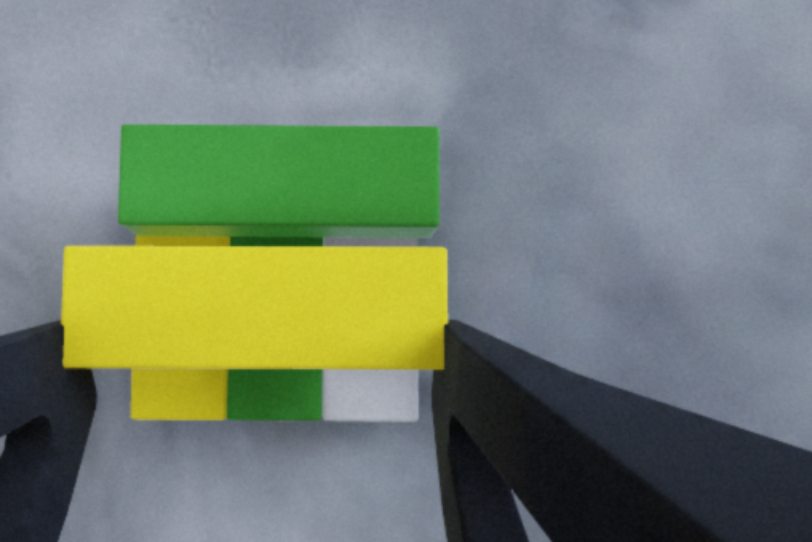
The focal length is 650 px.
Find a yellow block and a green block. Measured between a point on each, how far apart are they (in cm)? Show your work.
Yellow block: pixel (176, 290), depth ≈ 8.6 cm
Green block: pixel (365, 176), depth ≈ 10.3 cm
Offset in the image plane ≈ 3.2 cm
Depth offset = 10.3 - 8.6 = 1.7 cm
Total distance = √(offset in the image plane² + depth offset²) = √(3.2² + 1.7²) = 3.6 cm
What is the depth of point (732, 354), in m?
0.143
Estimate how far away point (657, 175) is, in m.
0.145
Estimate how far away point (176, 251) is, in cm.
8.6
